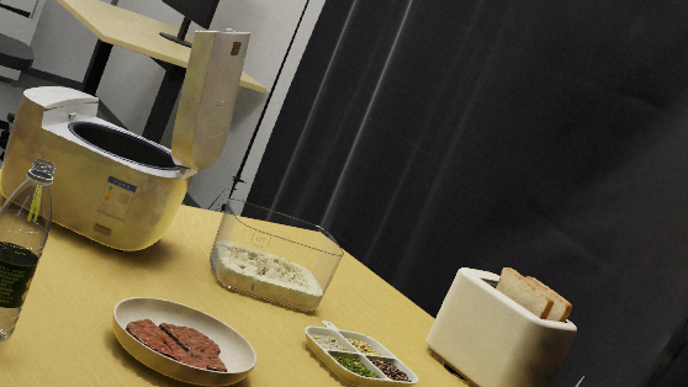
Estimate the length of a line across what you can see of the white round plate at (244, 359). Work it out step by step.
Physical size ~ 20.6 cm
Edges: (112, 314), (251, 370)
Apparent size = sqrt((251 - 112)**2 + (370 - 314)**2) = 150 px
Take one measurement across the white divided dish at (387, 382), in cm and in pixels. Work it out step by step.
Physical size ~ 18.2 cm
Edges: (305, 333), (410, 385)
Apparent size = sqrt((410 - 305)**2 + (385 - 333)**2) = 117 px
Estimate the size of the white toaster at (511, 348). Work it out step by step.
Physical size ~ 23.2 cm
Edges: (441, 304), (556, 377)
Apparent size = sqrt((556 - 441)**2 + (377 - 304)**2) = 136 px
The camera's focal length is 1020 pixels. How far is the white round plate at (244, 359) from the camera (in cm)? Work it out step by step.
Distance from the camera = focal length * physical size / apparent size = 1020 * 20.6 / 150 = 140.1 cm
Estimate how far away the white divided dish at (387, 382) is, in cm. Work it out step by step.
Distance from the camera = focal length * physical size / apparent size = 1020 * 18.2 / 117 = 158.7 cm
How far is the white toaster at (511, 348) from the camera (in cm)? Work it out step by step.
Distance from the camera = focal length * physical size / apparent size = 1020 * 23.2 / 136 = 174.0 cm
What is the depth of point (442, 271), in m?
2.78
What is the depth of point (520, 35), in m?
2.75
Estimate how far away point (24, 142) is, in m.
1.69
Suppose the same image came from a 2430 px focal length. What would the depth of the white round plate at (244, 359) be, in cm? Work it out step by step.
Distance from the camera = focal length * physical size / apparent size = 2430 * 20.6 / 150 = 333.7 cm
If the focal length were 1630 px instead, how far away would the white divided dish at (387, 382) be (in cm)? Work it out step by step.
Distance from the camera = focal length * physical size / apparent size = 1630 * 18.2 / 117 = 253.6 cm
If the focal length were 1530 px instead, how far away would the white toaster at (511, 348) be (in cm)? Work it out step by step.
Distance from the camera = focal length * physical size / apparent size = 1530 * 23.2 / 136 = 261.0 cm
